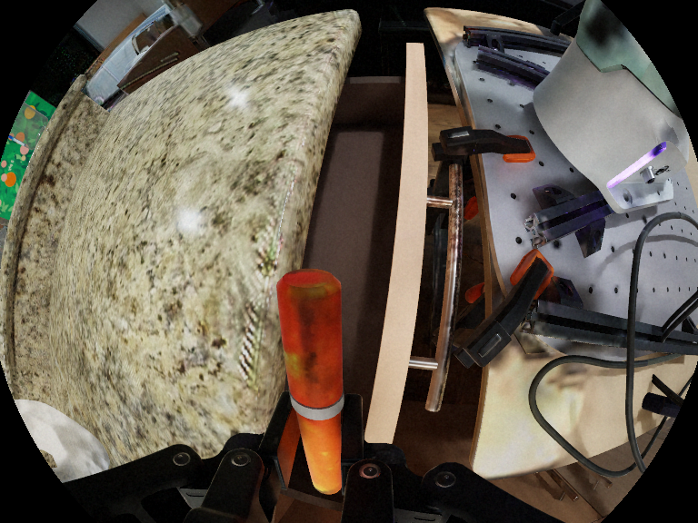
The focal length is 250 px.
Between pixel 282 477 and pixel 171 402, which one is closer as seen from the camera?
pixel 282 477

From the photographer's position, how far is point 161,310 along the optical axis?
12.7 cm

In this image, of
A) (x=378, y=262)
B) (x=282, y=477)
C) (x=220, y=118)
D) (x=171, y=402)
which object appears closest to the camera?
(x=282, y=477)

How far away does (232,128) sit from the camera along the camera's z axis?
0.476ft

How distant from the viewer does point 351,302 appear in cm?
23.7

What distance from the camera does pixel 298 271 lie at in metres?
0.072

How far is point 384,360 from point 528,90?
33.1 centimetres

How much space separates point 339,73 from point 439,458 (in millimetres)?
623

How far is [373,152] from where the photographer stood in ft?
0.869

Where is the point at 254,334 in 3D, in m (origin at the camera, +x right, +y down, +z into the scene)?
(-0.046, 0.035, 0.112)

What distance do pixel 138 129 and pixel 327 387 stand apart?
33.5 centimetres

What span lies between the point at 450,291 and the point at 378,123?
21.8 cm

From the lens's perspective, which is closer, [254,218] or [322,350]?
[322,350]

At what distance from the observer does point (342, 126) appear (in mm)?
281

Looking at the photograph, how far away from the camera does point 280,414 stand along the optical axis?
7.5 centimetres

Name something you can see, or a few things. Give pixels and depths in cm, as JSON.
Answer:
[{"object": "orange marker", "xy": [313, 433], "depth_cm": 7.7}]

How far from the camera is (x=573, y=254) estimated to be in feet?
0.514

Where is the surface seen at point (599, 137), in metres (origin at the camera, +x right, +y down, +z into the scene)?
(0.196, -0.097, 0.107)
